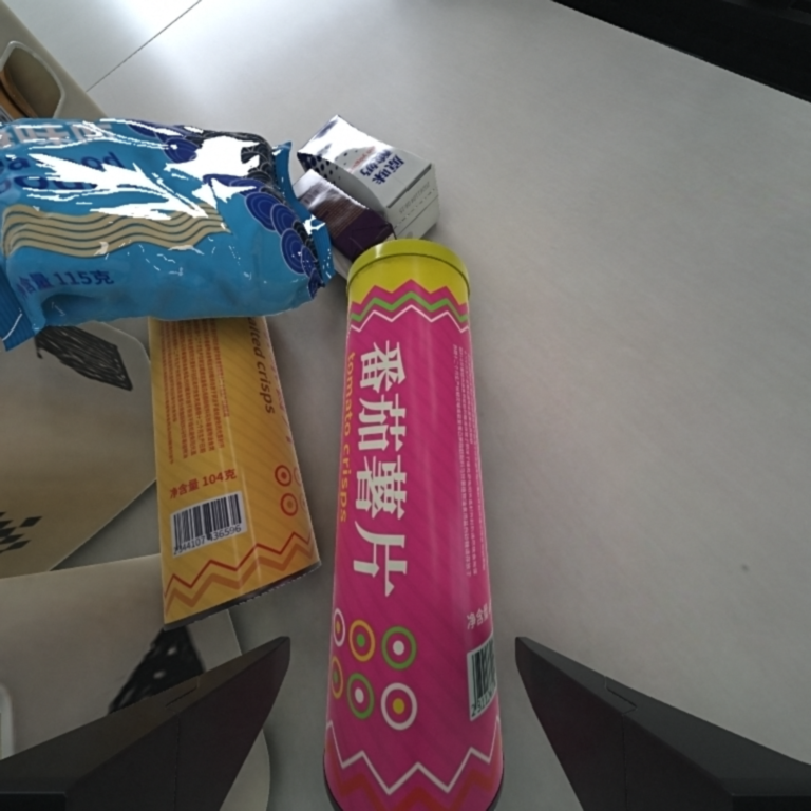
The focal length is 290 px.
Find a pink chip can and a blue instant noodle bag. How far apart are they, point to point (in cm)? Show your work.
Pink chip can: pixel (387, 697), depth ≈ 8.9 cm
Blue instant noodle bag: pixel (169, 220), depth ≈ 12.5 cm
Gap in the image plane ≈ 19.7 cm
Depth gap = 12.5 − 8.9 = 3.6 cm
Total distance = √(gap in the image plane² + depth gap²) = √(19.7² + 3.6²) = 20.0 cm
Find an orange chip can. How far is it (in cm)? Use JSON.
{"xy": [229, 409], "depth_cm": 14.4}
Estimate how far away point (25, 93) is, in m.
0.247
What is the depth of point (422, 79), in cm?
26.8
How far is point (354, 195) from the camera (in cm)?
19.2
